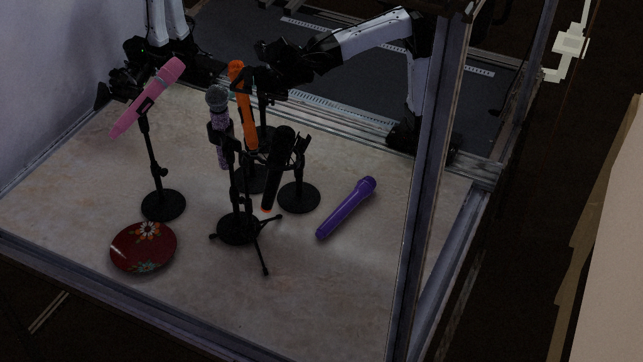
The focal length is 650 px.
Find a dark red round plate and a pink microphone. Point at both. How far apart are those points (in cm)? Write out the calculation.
Dark red round plate: pixel (137, 241), depth ≈ 162.4 cm
Pink microphone: pixel (175, 70), depth ≈ 148.1 cm
Gap across the image ≈ 42.1 cm
Depth gap = 162.4 - 148.1 = 14.3 cm
Distance = √(gap across the image² + depth gap²) = √(42.1² + 14.3²) = 44.5 cm
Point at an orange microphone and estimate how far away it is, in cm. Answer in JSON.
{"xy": [251, 126], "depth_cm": 160.4}
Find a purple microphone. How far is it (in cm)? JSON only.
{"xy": [369, 183], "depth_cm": 171.5}
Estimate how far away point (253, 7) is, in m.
2.393
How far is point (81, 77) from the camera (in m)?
1.991
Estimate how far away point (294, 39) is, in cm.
225.4
